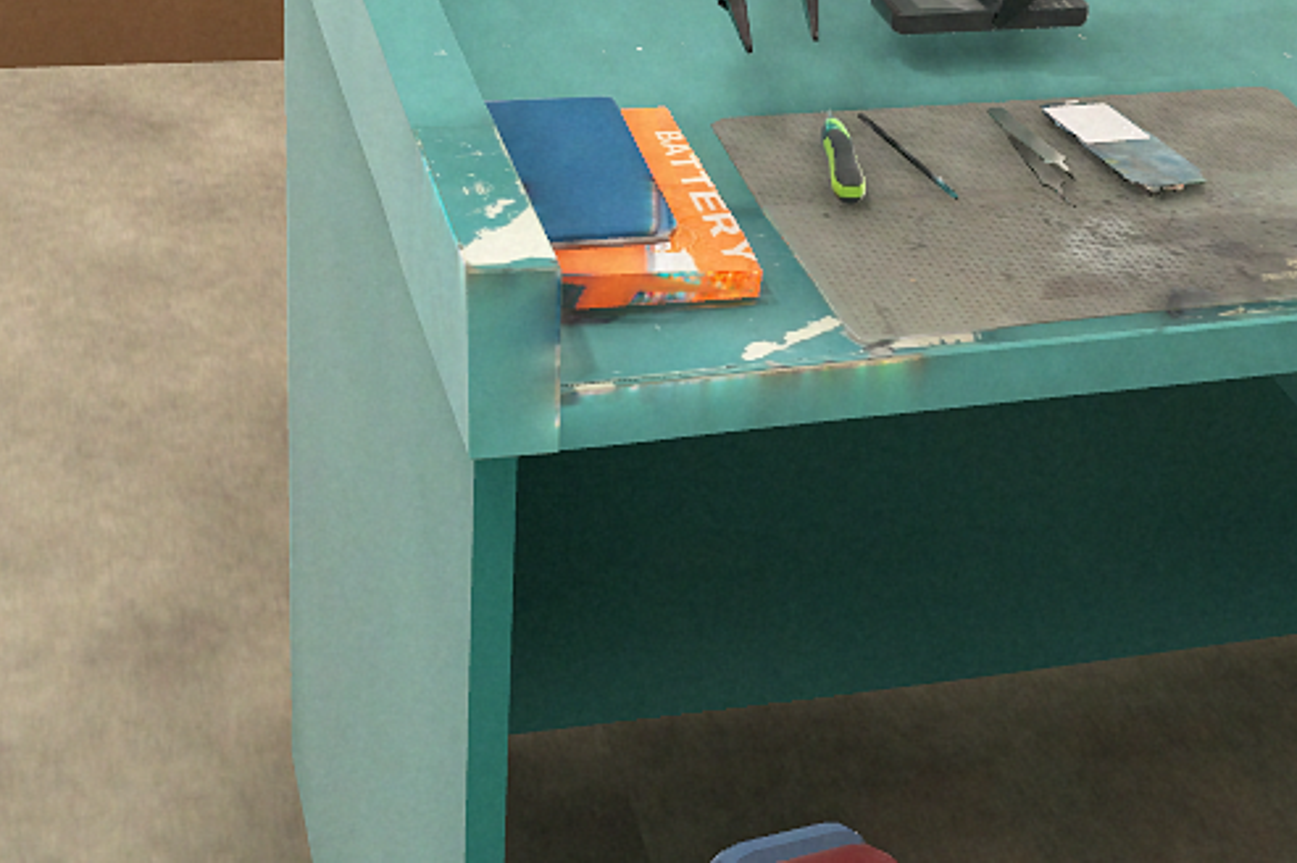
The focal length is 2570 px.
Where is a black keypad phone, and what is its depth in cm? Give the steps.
Pixel: (969, 11)
Edge pixels: (873, 9), (1085, 1)
Span in the image = √((1085 − 873)² + (9 − 1)²) = 212 px
Physical span ≈ 12.9 cm
Depth = focal length × physical span ÷ span in the image = 2570 × 12.9 ÷ 212 = 156.4 cm
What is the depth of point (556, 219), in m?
1.252
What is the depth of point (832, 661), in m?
2.263
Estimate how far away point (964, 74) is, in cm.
153.0
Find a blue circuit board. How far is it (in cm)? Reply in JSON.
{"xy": [1119, 138], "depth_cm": 144.6}
